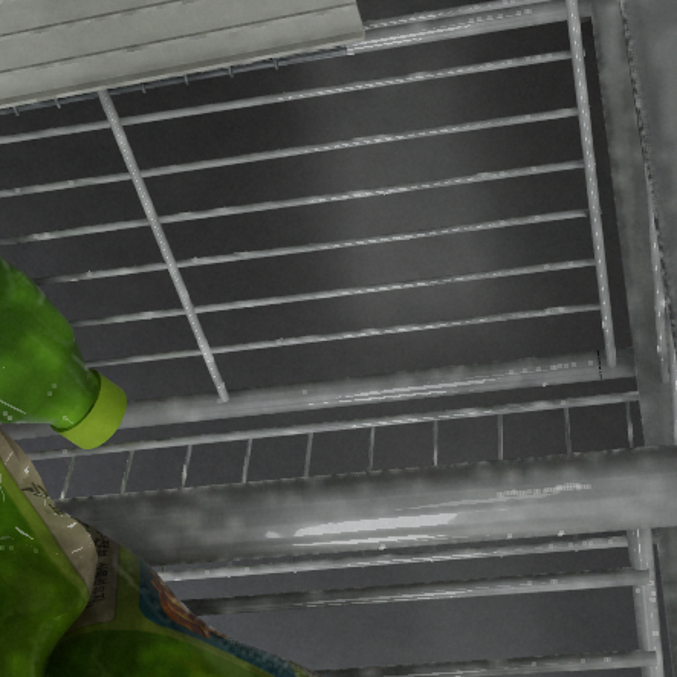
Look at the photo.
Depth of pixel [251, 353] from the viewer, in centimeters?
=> 107.9 cm.
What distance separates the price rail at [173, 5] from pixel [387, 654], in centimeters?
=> 100.6 cm.
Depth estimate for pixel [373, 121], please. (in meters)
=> 0.922 m.
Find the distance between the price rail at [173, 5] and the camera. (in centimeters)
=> 44.7 cm.
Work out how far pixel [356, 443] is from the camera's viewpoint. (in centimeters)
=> 114.4 cm.
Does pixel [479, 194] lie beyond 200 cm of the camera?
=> Nope.
